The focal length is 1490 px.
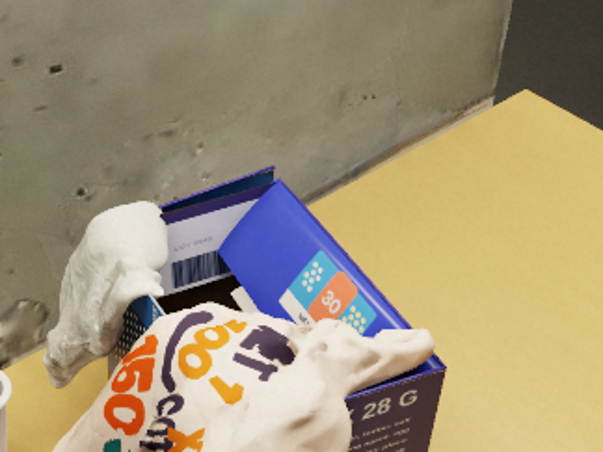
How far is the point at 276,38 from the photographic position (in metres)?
1.424

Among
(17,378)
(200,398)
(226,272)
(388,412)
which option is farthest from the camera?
(17,378)

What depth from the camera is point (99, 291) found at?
114.7 centimetres

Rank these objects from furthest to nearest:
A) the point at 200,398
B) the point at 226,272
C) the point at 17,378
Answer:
the point at 17,378 > the point at 226,272 > the point at 200,398

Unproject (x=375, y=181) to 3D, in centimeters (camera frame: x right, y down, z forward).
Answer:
(8.0, -4.9, 163.8)

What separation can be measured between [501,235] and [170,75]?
17.08 inches

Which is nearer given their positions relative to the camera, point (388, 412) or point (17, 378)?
point (388, 412)

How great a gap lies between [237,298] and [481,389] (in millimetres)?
311

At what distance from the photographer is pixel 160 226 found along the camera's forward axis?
3.832 feet

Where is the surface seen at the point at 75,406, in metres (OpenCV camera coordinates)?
(-0.203, 0.162, 1.325)

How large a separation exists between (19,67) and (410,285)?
0.493 meters

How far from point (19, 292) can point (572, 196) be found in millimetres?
642

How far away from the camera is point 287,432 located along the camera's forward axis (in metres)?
0.986

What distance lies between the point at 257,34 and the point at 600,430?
1.580 ft

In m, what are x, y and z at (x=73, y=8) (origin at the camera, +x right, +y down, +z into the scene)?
(-0.184, -0.176, 1.205)

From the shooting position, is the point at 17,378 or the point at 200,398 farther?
the point at 17,378

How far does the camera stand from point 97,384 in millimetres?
1350

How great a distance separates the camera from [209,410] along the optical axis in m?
0.993

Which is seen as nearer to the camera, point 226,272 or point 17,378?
point 226,272

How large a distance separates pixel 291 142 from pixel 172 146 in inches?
7.06

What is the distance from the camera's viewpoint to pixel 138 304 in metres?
1.128

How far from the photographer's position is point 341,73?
1.533m

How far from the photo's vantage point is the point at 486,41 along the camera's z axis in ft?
5.639
